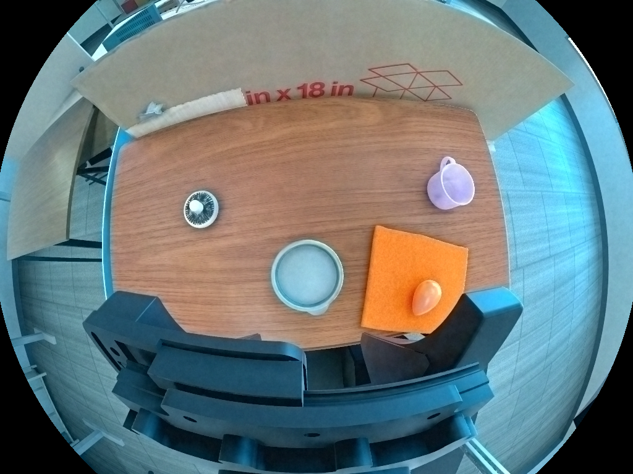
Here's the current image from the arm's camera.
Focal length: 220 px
(1) Identify the one closer to the camera: pixel <526, 345> or the light purple cup at <451, 182>.
Solution: The light purple cup at <451, 182>.
(2) Depth reading at the egg at <421, 299>?
Solution: 221 mm.
(3) What is the depth value of the flattened carton at <218, 34>?
Solution: 140 mm.
(4) which is deeper pixel <81, 276> or pixel <345, 309>
Solution: Pixel <81, 276>.
(5) depth from camera for pixel <196, 176>
Solution: 259 mm.
